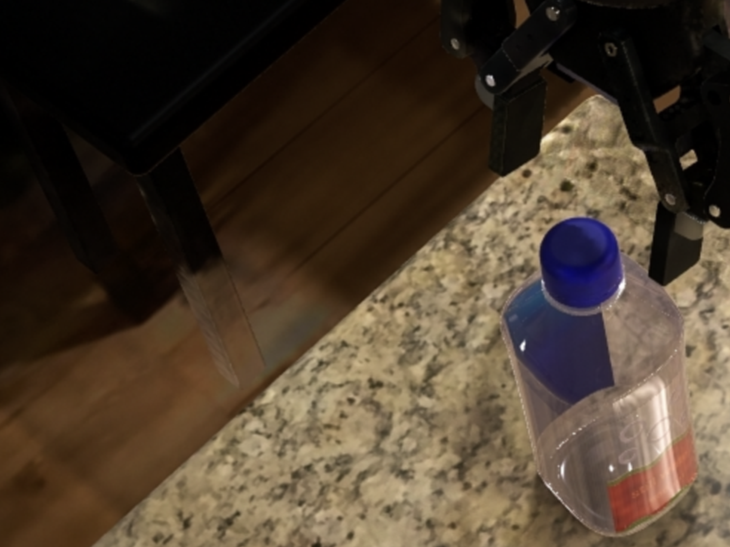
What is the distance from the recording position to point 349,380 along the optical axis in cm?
95.2

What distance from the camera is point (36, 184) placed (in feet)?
7.206

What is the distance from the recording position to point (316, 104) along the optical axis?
86.10 inches

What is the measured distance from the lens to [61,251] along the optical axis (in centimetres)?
213.7

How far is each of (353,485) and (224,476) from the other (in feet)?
0.203

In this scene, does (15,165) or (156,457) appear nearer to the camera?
(156,457)

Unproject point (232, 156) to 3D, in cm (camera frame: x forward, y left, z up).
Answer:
(216.7, 14.3, 12.6)

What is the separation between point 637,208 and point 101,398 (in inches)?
44.32

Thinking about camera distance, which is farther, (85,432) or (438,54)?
(438,54)

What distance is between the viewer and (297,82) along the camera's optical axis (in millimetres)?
2210

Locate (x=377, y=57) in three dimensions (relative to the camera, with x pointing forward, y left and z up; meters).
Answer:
(2.210, -0.014, 0.237)

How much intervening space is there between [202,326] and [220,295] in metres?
0.065

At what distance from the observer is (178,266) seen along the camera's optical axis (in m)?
1.806

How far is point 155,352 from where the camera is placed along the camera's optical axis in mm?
2040

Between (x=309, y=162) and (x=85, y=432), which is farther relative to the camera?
(x=309, y=162)

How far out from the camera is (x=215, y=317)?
185.4 cm

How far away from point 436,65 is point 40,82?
627 millimetres
